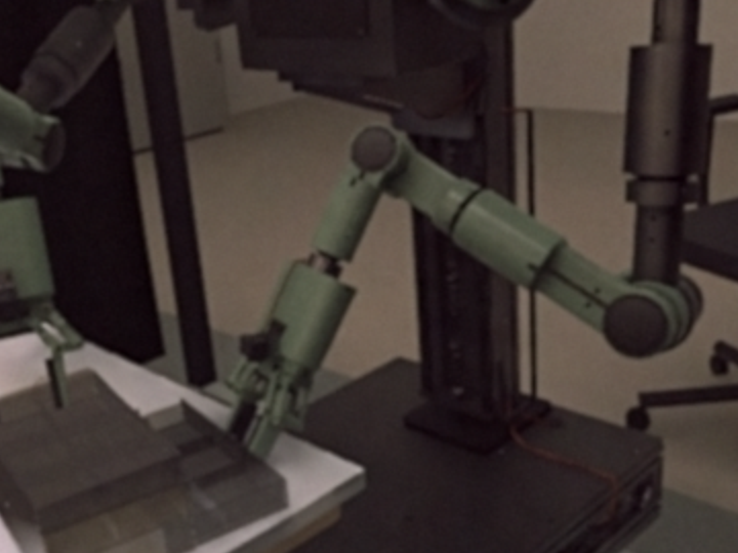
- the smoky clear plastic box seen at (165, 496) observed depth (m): 0.83
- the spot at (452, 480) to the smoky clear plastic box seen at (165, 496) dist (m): 0.70
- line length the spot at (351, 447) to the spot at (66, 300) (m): 1.09
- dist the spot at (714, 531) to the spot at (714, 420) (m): 0.45
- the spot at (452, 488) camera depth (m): 1.43
